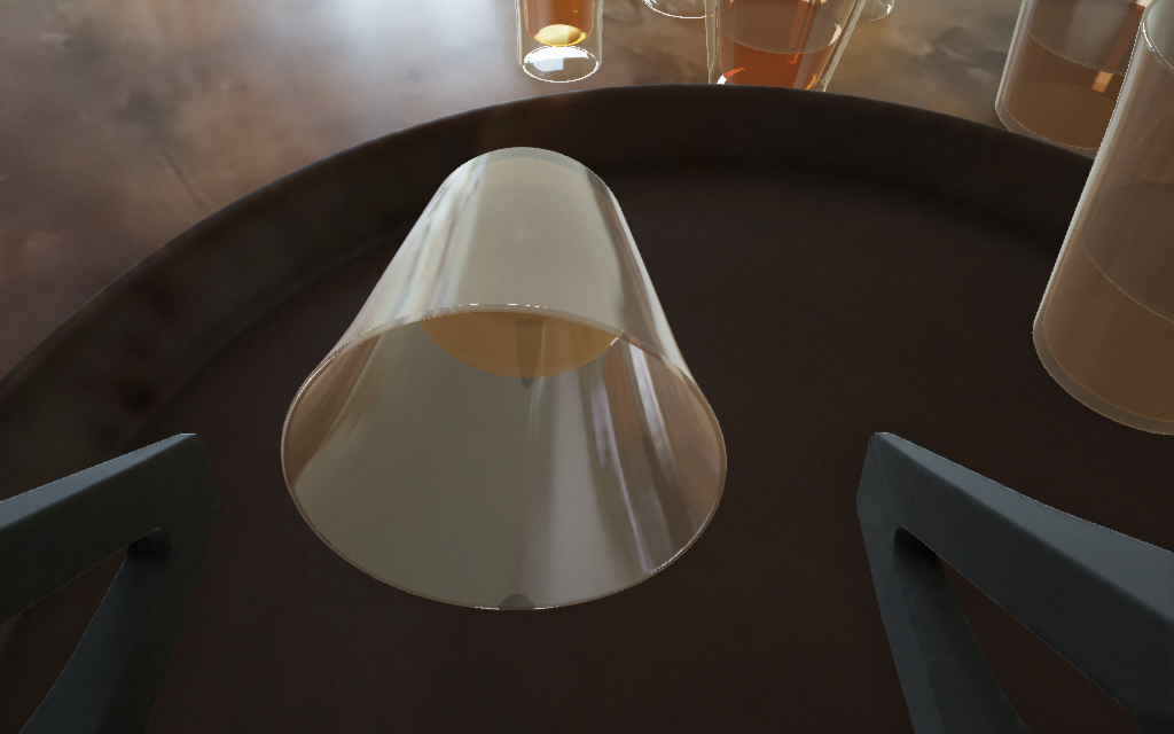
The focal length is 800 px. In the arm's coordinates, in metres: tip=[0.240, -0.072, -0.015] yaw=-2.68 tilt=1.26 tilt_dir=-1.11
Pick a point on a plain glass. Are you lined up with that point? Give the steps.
Plain glass: pixel (527, 348)
Going straight down, the gripper lands at: (546, 621)
Offset right in the image ≈ -0.007 m
Offset up in the image ≈ 0.067 m
Image right, in the arm's axes = (cos(yaw), sin(yaw)) = (cos(-2.68), sin(-2.68)) = (-0.895, -0.445)
Image up, in the arm's axes = (-sin(yaw), cos(yaw)) = (0.445, -0.895)
Move = offset right * image right + offset up * image up = -0.007 * (-0.895, -0.445) + 0.067 * (0.445, -0.895) = (0.036, -0.057) m
Goal = tip + move = (0.240, -0.072) + (0.036, -0.057) = (0.276, -0.129) m
Distance to move = sqrt(0.036^2 + (-0.057)^2) = 0.067 m
Lined up (within 0.02 m)? 0.067 >= 0.02, so no
